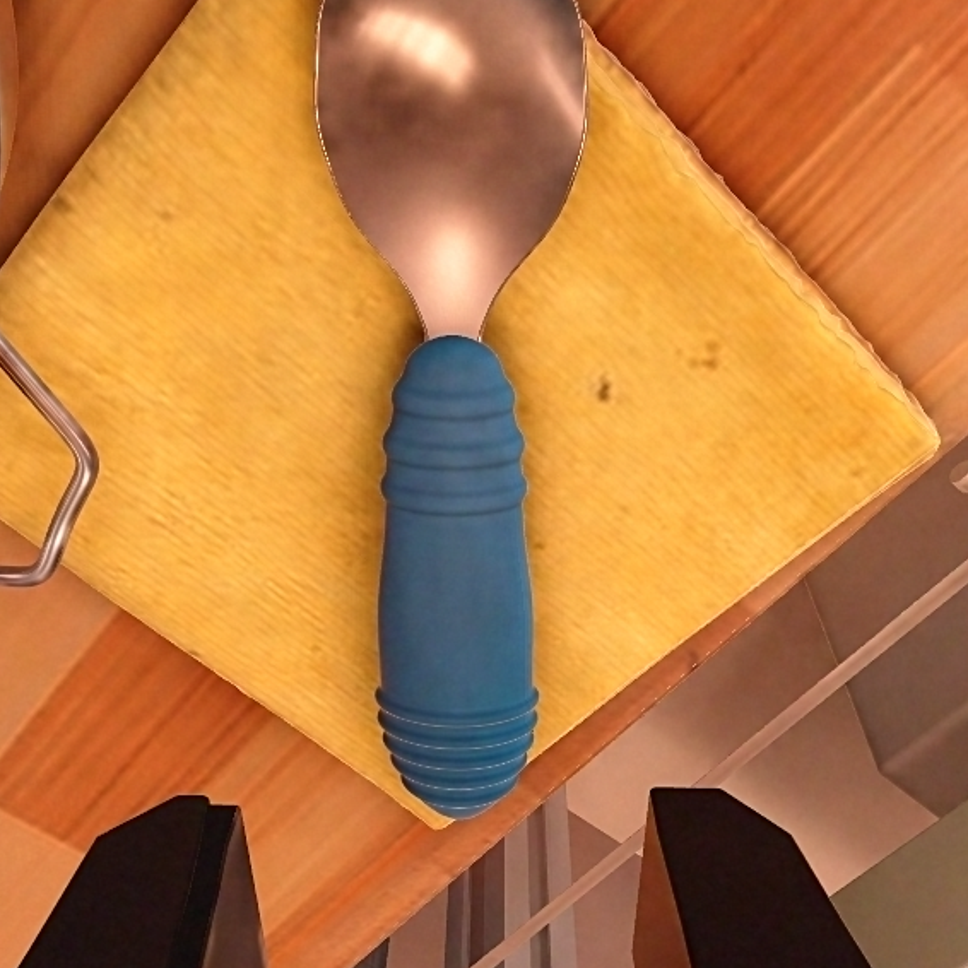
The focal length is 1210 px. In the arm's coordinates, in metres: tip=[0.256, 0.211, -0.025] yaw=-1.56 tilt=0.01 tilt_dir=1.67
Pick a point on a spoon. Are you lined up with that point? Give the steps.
Spoon: pixel (450, 156)
Going straight down, the gripper lands at: (467, 568)
Gap right in the picture ≈ -0.001 m
Gap up in the picture ≈ 0.048 m
Picture right, in the arm's axes = (cos(yaw), sin(yaw)) = (cos(-1.56), sin(-1.56)) = (0.011, -1.000)
Picture up, in the arm's axes = (-sin(yaw), cos(yaw)) = (1.000, 0.011)
Move = gap right × picture right + gap up × picture up = -0.001 × (0.011, -1.000) + 0.048 × (1.000, 0.011) = (0.048, 0.002) m
Goal = tip + move = (0.256, 0.211) + (0.048, 0.002) = (0.304, 0.213) m
Distance to move = √(0.048² + 0.002²) = 0.048 m
Lined up (within 0.02 m)? 0.048 ≥ 0.02, so no
